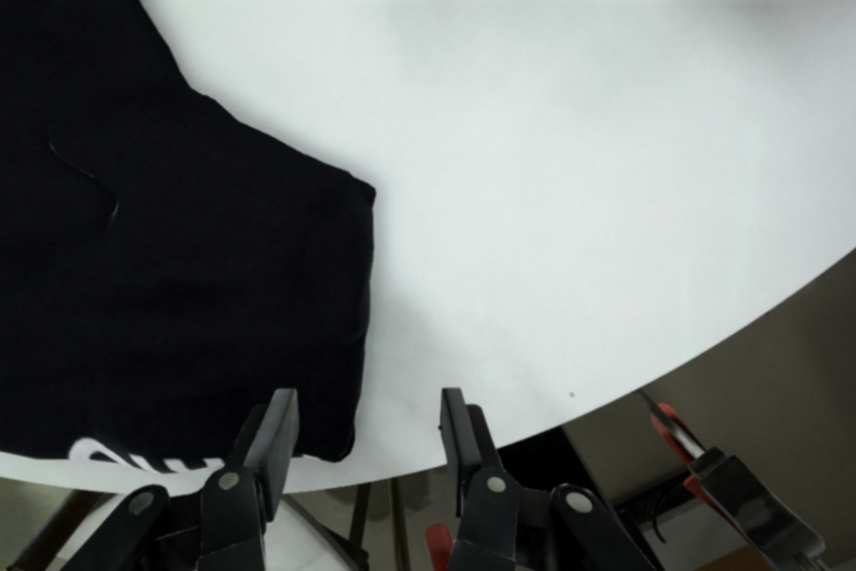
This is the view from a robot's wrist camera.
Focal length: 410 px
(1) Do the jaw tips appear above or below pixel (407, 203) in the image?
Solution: below
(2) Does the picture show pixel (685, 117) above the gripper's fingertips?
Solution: yes
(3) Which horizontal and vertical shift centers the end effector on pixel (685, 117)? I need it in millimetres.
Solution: right by 139 millimeters, up by 97 millimeters
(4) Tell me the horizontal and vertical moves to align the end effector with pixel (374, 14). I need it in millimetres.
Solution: right by 2 millimeters, up by 136 millimeters
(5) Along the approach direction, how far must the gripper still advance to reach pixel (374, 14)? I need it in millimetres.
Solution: 69 millimeters
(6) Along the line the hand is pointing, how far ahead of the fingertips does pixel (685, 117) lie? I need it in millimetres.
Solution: 71 millimeters
